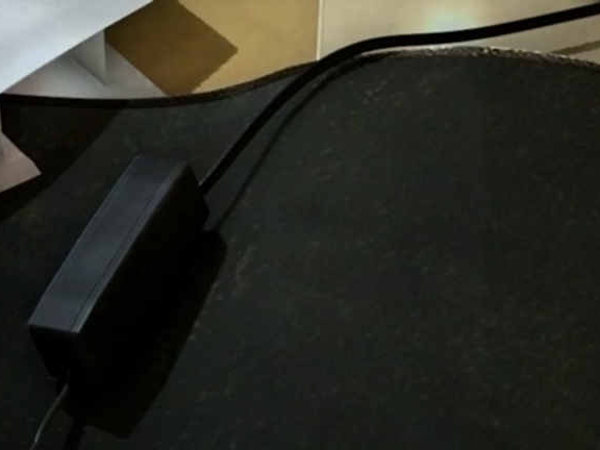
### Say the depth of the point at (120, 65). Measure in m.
0.679m

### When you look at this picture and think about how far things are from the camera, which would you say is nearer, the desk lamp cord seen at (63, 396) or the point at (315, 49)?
the desk lamp cord seen at (63, 396)

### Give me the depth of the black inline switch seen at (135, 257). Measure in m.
0.600m

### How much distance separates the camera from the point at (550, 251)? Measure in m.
0.606m

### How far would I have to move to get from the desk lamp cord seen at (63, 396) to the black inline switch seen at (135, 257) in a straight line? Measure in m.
0.035m

